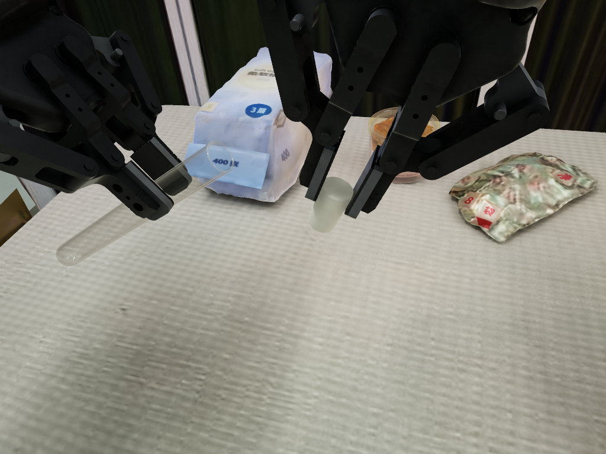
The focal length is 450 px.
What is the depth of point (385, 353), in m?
0.37
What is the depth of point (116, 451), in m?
0.33
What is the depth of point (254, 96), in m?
0.54
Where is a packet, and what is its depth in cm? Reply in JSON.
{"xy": [542, 193], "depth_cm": 48.6}
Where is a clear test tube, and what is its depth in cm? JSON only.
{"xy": [208, 163], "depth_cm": 25.6}
